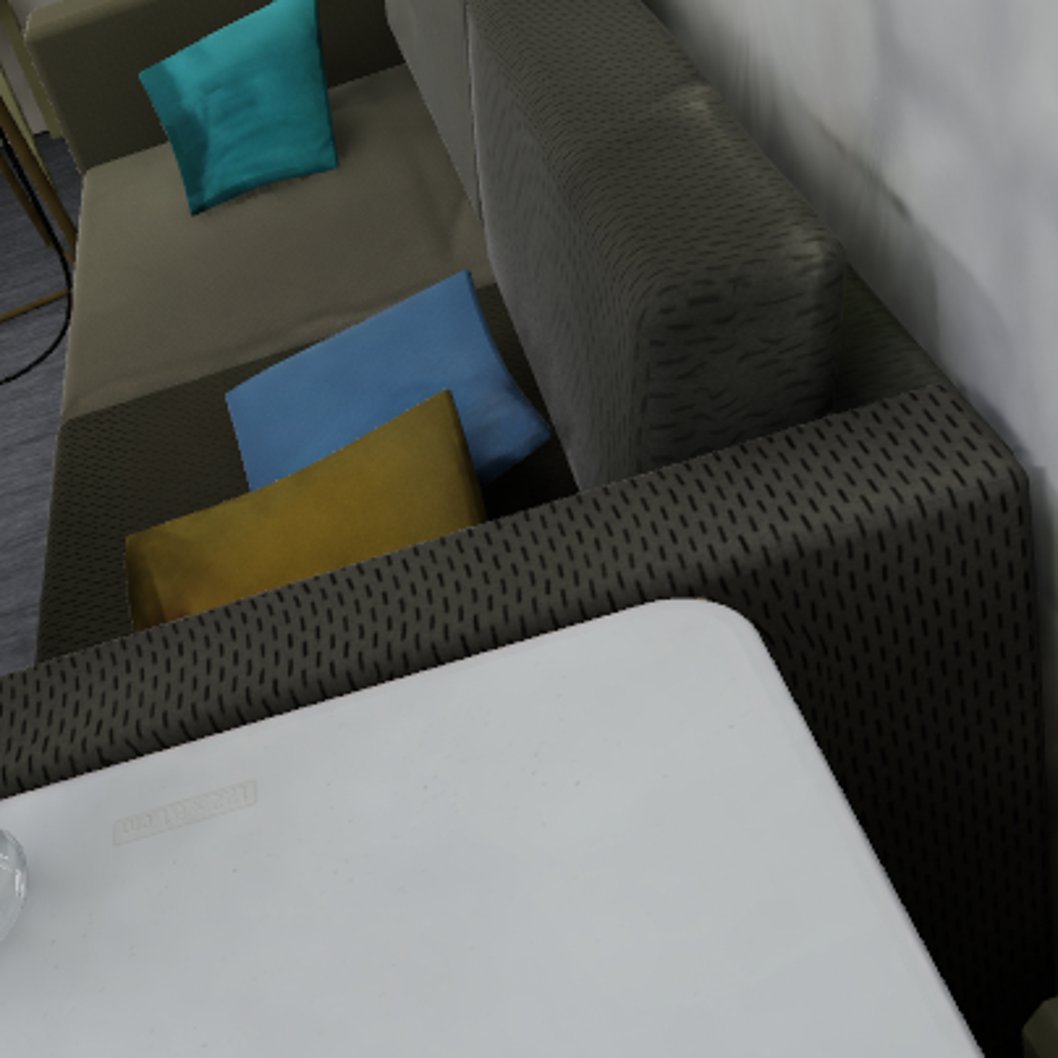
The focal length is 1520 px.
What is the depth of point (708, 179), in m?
1.007
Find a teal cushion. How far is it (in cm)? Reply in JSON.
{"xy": [263, 92], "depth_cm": 195.8}
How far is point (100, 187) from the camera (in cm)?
214.9
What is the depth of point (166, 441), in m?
1.525
